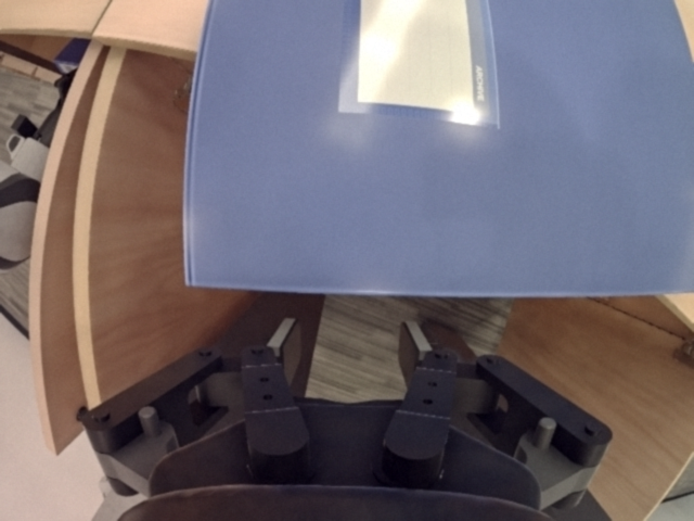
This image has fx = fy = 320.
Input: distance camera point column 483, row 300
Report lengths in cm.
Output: 108.0 cm.
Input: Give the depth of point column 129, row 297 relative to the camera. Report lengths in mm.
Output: 239 mm.
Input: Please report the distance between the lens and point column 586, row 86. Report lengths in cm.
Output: 10.8 cm.
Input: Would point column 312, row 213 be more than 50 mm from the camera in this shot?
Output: Yes.
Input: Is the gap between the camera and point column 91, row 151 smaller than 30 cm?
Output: Yes.
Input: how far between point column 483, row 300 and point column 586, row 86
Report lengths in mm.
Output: 1067 mm.
